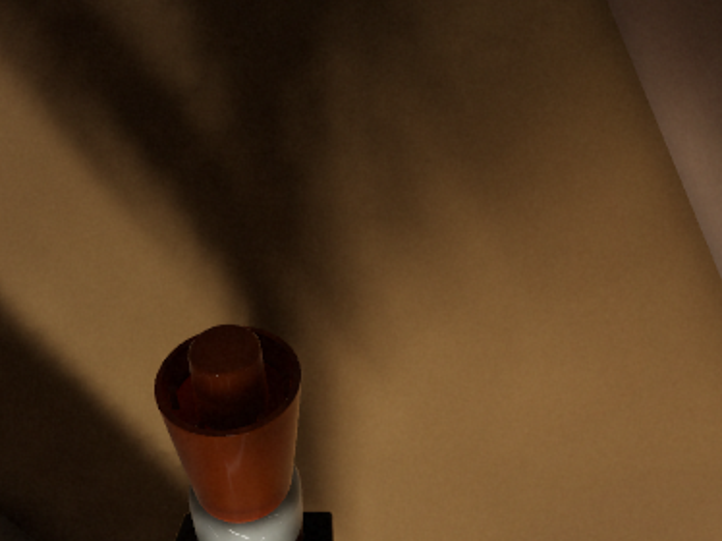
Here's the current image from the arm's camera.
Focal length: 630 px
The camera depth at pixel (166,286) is 5.5 inches.
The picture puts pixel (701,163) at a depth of 4.9 inches.
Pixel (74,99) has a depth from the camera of 4.6 inches.
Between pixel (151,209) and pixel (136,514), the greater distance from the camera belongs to pixel (136,514).
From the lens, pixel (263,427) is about 3.0 inches away.
